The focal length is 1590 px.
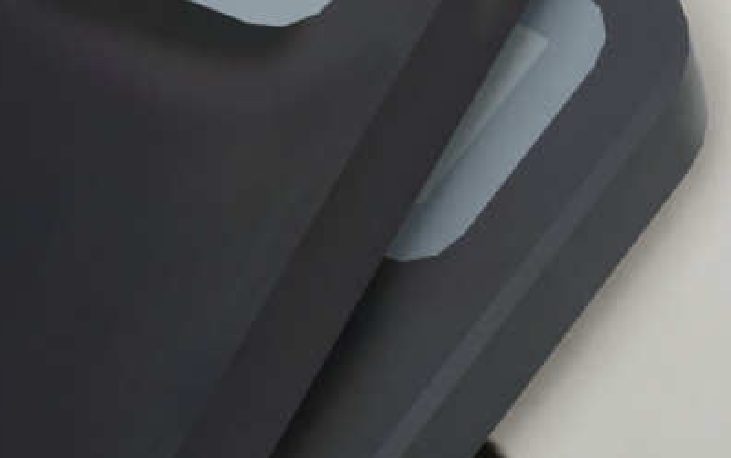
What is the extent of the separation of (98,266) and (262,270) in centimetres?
1.4

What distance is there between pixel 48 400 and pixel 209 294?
1.5cm

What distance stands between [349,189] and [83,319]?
0.023 metres

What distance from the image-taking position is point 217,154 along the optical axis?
5.02 inches

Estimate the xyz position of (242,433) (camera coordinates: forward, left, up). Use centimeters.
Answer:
(12.7, 1.0, -1.6)

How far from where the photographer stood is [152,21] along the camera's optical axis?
13.5 cm

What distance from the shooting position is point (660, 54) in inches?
5.71

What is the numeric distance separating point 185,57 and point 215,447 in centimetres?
3.2

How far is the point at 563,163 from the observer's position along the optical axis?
0.143 m

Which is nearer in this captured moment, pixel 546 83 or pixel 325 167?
pixel 325 167

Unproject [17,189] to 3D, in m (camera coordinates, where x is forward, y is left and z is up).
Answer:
(0.131, 0.028, 0.003)

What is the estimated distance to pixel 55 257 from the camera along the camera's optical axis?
0.128 metres

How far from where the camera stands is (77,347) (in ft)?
0.406

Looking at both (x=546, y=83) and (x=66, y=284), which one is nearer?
(x=66, y=284)

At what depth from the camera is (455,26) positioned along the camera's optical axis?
5.25 inches

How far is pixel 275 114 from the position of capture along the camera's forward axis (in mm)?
128

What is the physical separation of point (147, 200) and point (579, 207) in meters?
0.039

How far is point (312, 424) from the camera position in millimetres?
139

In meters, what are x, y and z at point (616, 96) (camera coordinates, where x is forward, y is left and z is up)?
(0.144, -0.023, 0.012)
